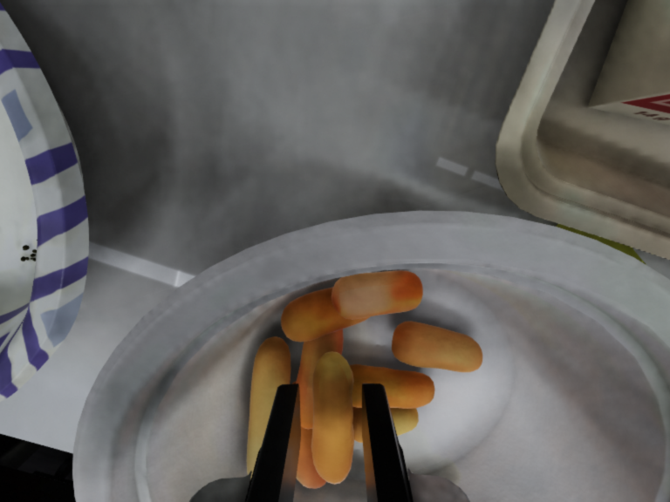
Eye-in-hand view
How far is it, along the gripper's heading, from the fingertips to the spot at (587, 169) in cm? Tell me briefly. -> Roughly 1.2cm ahead of the tips.
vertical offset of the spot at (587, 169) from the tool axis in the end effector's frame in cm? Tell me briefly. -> About 7.1cm up.
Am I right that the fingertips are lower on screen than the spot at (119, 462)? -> No.
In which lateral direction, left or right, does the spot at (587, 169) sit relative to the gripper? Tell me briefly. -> Right for the spot at (587, 169).
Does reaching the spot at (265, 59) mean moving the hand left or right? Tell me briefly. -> Left, no doubt.
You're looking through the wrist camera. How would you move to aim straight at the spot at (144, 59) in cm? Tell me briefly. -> Shift 5.7cm to the left and 10.3cm up.
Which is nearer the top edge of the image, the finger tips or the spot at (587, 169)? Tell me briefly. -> The spot at (587, 169) is closer to the top edge than the finger tips.
